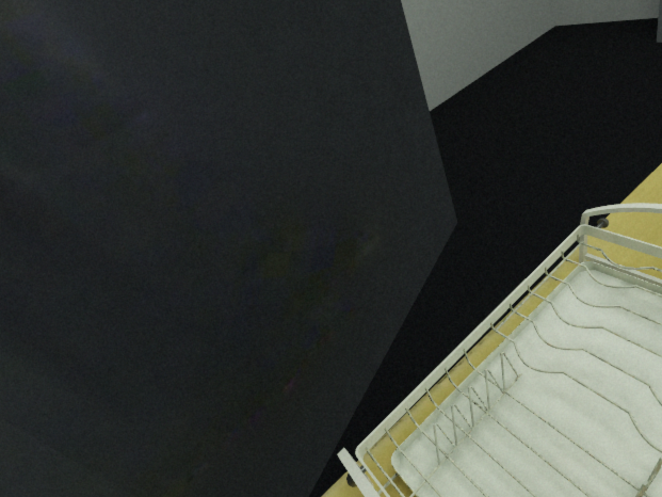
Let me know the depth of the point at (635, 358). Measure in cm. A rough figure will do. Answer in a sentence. I'd estimate 40cm.
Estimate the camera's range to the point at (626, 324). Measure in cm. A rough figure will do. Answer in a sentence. I'd say 43cm.
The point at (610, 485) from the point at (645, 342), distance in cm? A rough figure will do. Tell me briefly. 16cm
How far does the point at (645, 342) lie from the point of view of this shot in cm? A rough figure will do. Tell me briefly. 41cm.
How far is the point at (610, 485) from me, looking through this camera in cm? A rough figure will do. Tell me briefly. About 34cm from the camera.
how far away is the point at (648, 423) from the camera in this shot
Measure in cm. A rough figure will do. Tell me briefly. Approximately 36cm.
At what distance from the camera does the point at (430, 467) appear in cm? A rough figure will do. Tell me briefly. Looks like 41cm.
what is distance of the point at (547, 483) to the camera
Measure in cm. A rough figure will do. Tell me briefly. Roughly 36cm.
